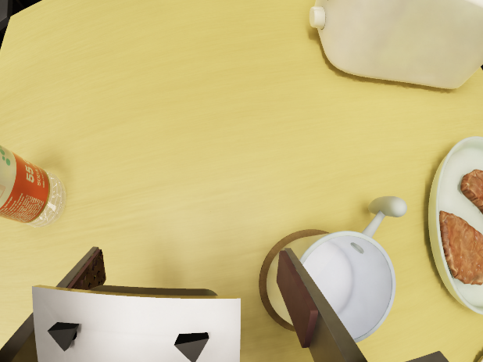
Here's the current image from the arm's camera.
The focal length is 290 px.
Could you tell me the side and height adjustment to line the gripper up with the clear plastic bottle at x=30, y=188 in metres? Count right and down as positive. (-0.152, -0.022)
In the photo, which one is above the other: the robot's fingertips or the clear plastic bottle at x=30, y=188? the clear plastic bottle at x=30, y=188
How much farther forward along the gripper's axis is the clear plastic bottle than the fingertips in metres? 0.090
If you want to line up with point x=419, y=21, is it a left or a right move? right
